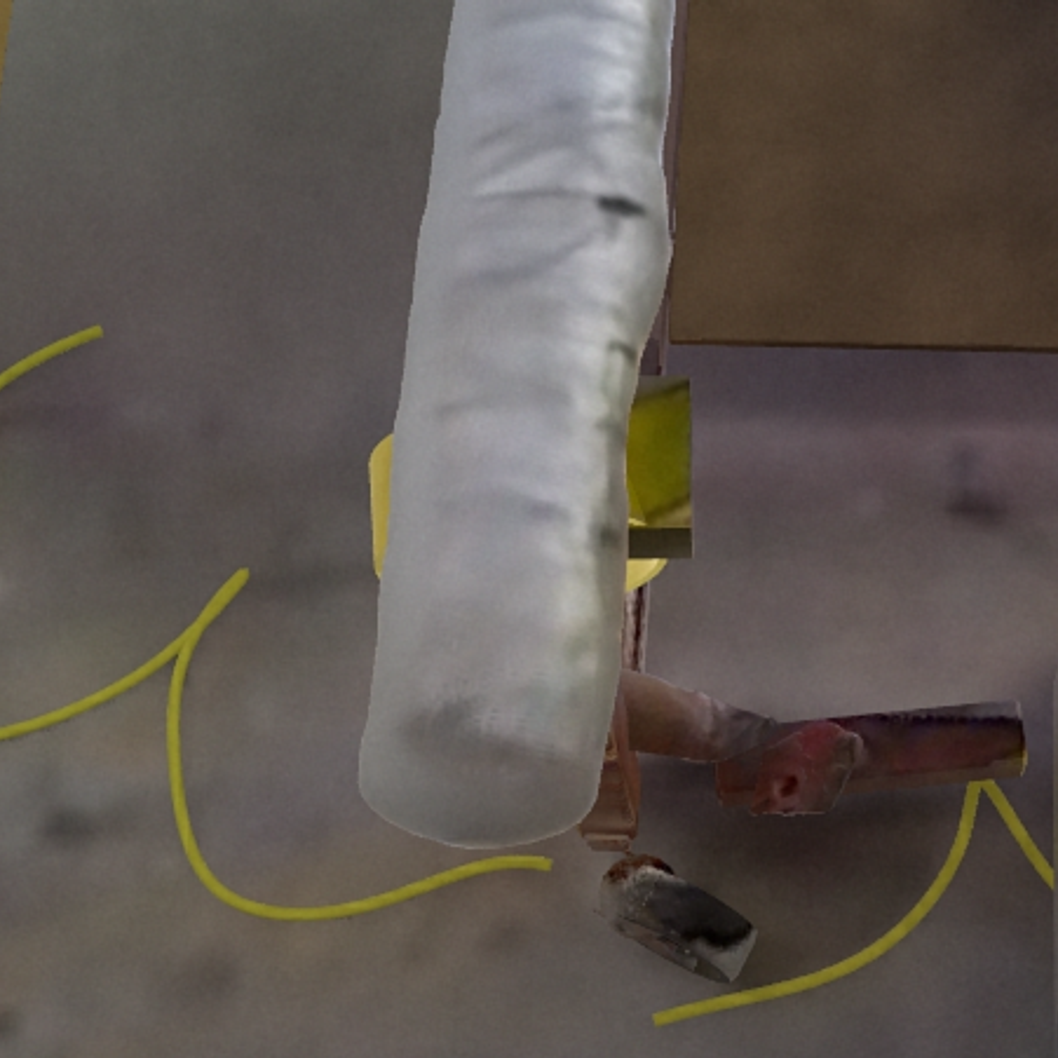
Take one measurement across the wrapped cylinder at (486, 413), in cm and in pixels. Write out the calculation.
True span: about 8.8 cm
Edge pixels: (399, 403), (628, 431)
Span in the image = sqrt((628 - 399)^2 + (431 - 403)^2) = 231 px
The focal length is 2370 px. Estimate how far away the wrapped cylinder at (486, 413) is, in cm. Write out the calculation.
Distance = focal length * true span / span in the image = 2370 * 8.8 / 231 = 90.3 cm
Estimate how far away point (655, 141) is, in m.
0.947
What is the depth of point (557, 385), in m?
0.887
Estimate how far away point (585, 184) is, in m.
0.917
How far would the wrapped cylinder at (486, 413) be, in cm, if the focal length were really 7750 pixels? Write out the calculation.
Distance = focal length * true span / span in the image = 7750 * 8.8 / 231 = 295.2 cm
